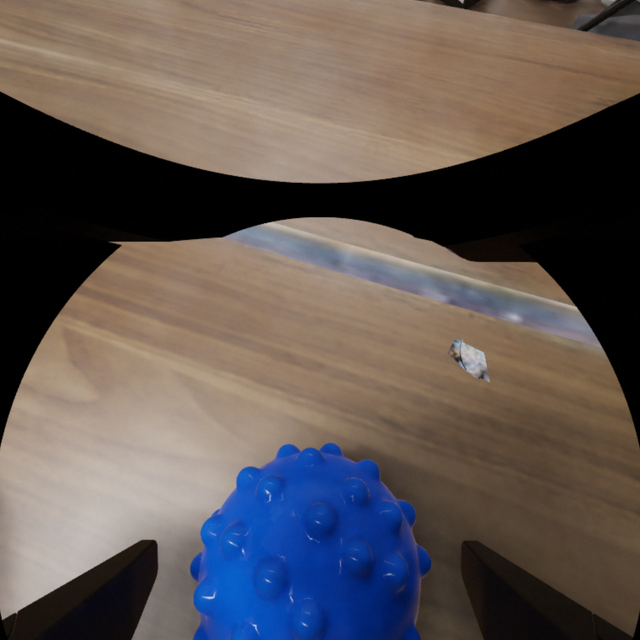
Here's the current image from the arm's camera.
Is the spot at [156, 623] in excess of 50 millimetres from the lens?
yes
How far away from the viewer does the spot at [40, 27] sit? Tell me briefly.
From the lens, the spot at [40, 27] is about 286 millimetres away.
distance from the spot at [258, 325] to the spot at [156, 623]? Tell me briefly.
Straight-line distance, the spot at [258, 325] to the spot at [156, 623]: 110 millimetres.
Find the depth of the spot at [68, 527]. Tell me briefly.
From where the picture was taken, the spot at [68, 527] is about 134 millimetres away.
